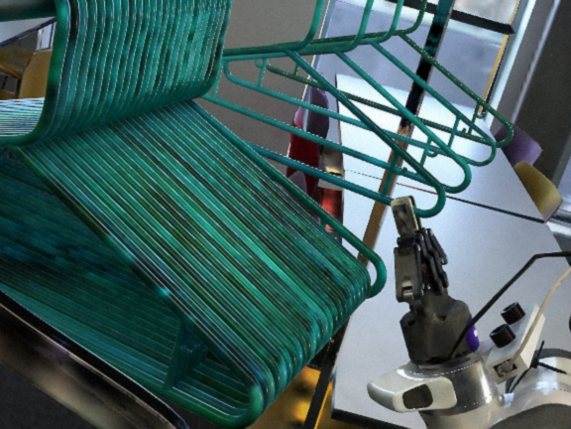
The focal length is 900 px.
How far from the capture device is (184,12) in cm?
65.4

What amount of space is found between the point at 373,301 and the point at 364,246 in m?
1.550

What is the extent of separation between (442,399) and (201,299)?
433mm

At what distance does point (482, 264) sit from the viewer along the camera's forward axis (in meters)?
2.685

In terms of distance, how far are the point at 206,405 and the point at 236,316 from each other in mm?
59

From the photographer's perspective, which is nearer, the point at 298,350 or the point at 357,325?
the point at 298,350

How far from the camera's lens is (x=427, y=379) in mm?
919

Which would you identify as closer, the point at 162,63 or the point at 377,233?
the point at 162,63

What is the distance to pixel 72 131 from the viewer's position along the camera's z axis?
1.936 ft

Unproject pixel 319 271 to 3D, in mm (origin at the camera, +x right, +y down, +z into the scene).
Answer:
(26, 43, 683)

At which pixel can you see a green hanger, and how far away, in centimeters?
[295,164], 96.8 centimeters

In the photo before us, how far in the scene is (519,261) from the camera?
278.9 centimetres

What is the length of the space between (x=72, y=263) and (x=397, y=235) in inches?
82.61

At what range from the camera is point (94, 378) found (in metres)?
0.458

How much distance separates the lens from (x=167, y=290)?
1.802 feet

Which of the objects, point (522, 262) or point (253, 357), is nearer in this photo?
point (253, 357)

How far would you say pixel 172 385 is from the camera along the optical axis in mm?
574

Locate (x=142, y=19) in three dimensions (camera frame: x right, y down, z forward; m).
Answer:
(-0.097, -0.132, 0.606)
